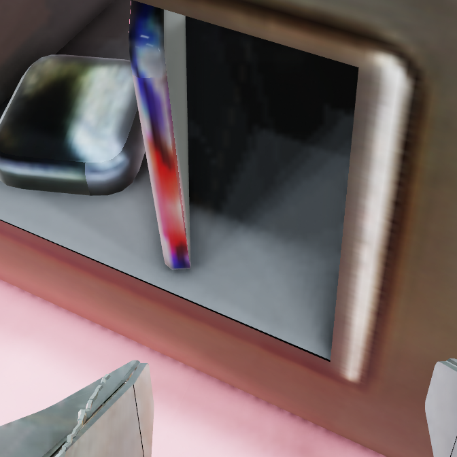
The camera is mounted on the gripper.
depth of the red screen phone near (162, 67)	16.9 cm.
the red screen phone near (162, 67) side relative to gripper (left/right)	Left.
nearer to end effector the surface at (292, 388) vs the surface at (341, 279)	The surface at (341, 279).
